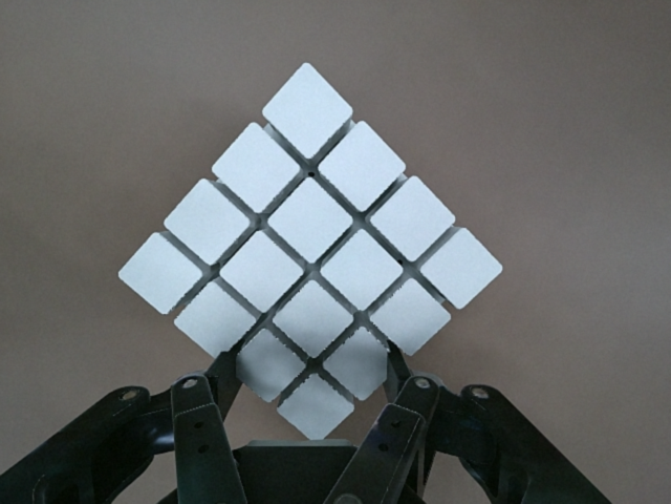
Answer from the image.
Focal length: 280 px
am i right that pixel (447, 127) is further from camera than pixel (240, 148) yep
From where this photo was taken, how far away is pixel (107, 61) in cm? about 18.0 cm
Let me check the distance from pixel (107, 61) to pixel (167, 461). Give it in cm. about 29.1 cm
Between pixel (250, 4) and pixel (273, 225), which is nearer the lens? pixel (273, 225)
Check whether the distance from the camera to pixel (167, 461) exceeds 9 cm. yep
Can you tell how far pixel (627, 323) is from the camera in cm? about 21.4 cm
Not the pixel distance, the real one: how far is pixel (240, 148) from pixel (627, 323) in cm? about 29.7 cm
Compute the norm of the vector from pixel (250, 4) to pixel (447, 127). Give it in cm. about 14.9 cm
